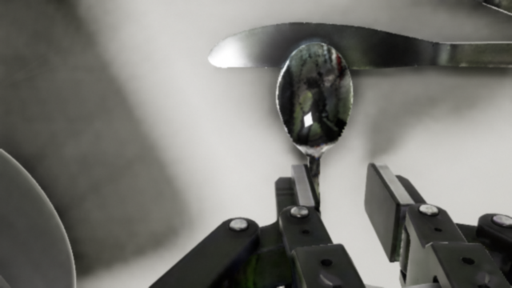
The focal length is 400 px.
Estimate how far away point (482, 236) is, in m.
0.113
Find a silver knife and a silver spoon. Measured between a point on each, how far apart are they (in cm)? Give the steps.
Silver knife: at (249, 50), depth ≈ 16.7 cm
Silver spoon: at (313, 80), depth ≈ 16.2 cm
Gap across the image ≈ 2.9 cm
Depth gap = 16.7 - 16.2 = 0.5 cm
Straight-line distance = √(gap across the image² + depth gap²) = √(2.9² + 0.5²) = 2.9 cm
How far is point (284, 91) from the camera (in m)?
0.167
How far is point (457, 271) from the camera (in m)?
0.087
